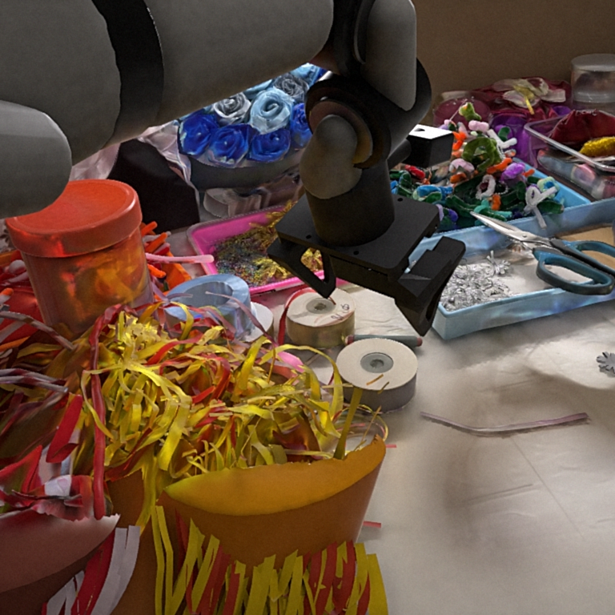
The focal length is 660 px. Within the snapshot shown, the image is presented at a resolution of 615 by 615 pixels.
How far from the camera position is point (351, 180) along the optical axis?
402 mm

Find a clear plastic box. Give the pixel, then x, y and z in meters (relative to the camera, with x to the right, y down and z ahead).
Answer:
(587,174), at (0.335, -0.159, 0.793)

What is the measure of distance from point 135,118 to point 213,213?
0.642m

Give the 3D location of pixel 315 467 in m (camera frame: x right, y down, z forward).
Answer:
(0.004, 0.093, 0.387)

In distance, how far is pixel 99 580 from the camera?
1.186 feet

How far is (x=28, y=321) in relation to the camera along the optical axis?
49.7 centimetres

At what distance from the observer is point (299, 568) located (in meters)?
0.374

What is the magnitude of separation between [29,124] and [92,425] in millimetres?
306

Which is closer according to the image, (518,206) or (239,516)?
(239,516)

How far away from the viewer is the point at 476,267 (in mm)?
728

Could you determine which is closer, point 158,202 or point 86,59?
point 86,59

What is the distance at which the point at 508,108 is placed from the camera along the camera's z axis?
0.900 metres

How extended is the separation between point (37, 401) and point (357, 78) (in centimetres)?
34.8

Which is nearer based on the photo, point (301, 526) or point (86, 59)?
point (86, 59)

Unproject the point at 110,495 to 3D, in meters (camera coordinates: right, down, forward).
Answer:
(-0.124, 0.118, 0.416)

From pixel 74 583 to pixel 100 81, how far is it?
0.278m

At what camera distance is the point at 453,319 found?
0.607 metres

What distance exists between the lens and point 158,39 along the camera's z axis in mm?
217
